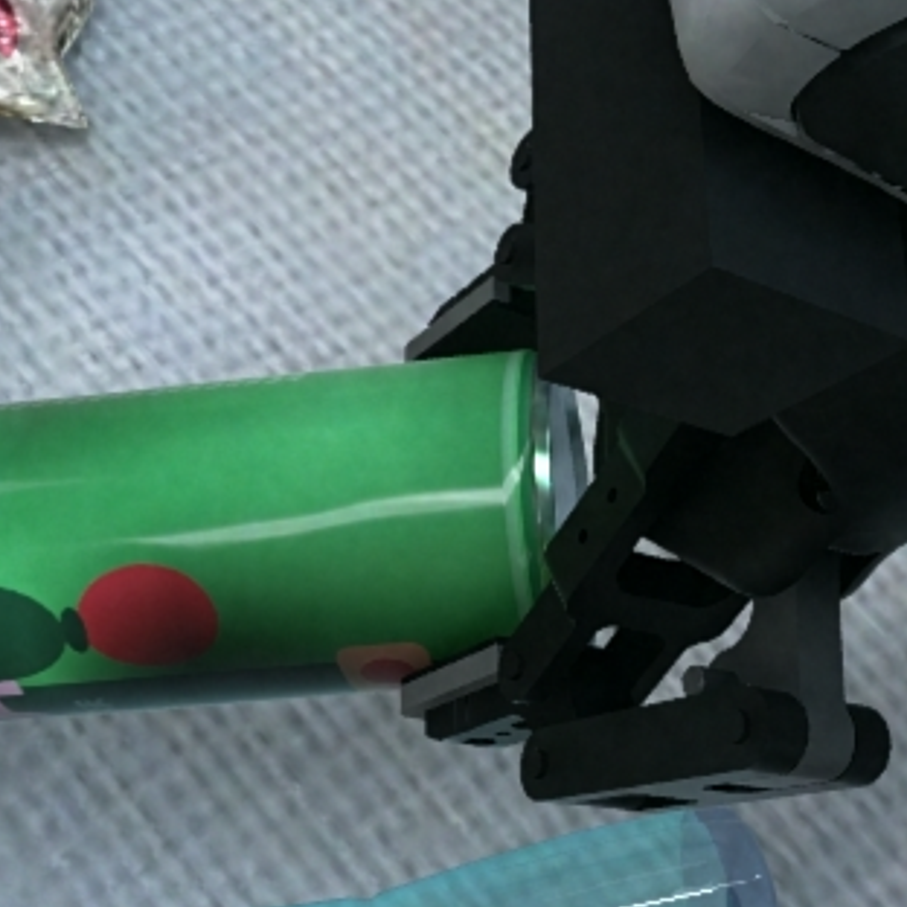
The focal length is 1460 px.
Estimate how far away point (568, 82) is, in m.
0.147
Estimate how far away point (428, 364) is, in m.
0.290
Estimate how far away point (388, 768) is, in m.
0.437
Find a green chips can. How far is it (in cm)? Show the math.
Position in the image: (82, 571)
Opposite edges: (43, 398), (74, 714)
Size in pixels = sqrt((74 - 43)^2 + (714 - 398)^2) = 318 px
True size ≈ 6.5 cm
Distance from the camera = focal length * true size / size in pixels = 1460 * 6.5 / 318 = 29.8 cm
